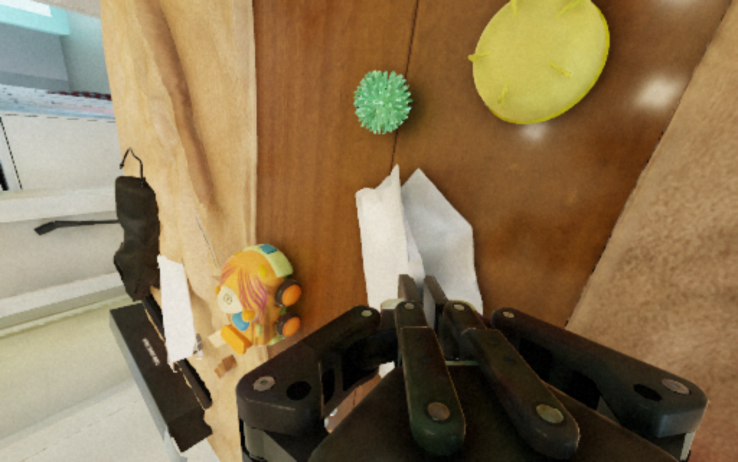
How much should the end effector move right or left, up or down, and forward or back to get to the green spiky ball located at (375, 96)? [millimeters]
left 22, up 113 and forward 39
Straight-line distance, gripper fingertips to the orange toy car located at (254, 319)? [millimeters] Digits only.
223
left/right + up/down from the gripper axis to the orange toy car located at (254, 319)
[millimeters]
left 152 and down 96
